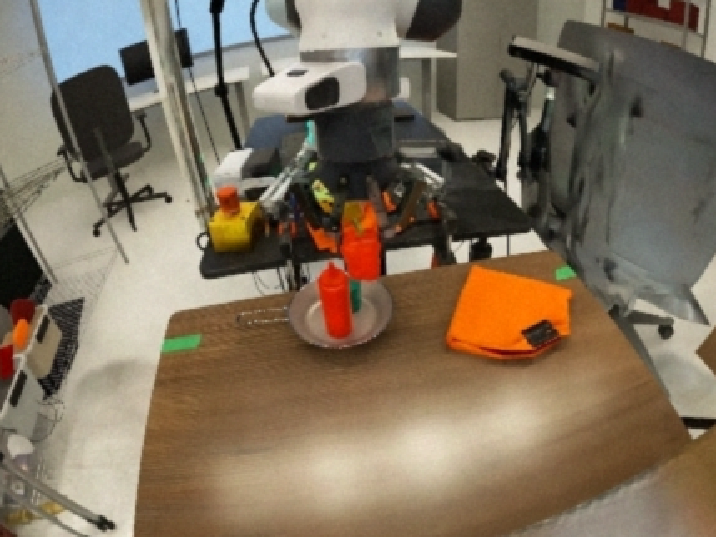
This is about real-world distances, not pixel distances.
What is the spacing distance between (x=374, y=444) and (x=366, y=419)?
0.031m

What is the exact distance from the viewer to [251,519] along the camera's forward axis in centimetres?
28.5

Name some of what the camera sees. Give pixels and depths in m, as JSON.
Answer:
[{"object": "silver pan", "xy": [307, 316], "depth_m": 0.492}, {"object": "yellow emergency stop box", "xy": [231, 222], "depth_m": 0.597}, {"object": "red basket", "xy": [5, 534], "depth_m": 0.624}, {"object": "bar clamp", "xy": [296, 271], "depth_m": 0.649}, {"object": "orange folded cloth", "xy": [504, 319], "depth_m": 0.439}]

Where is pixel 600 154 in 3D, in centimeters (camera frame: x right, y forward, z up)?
(52.8, 68.2, 26.0)

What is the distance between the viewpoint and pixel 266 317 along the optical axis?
19.65 inches

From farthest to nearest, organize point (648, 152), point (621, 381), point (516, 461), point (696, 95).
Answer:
point (648, 152) > point (696, 95) > point (621, 381) > point (516, 461)

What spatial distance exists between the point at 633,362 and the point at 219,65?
0.948m

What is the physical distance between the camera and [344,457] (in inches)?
13.20

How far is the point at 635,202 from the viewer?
0.676 metres

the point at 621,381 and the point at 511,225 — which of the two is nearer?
the point at 621,381

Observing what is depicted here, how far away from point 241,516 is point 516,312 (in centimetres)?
39.4

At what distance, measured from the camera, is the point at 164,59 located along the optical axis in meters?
0.507

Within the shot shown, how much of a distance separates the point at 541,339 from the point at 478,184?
449mm

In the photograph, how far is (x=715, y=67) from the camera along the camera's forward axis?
1.163 feet

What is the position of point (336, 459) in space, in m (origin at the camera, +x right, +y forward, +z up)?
(-0.021, 0.334, -0.187)

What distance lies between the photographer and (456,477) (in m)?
0.308

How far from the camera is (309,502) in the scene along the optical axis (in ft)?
0.981

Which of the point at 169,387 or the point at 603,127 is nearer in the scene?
the point at 169,387
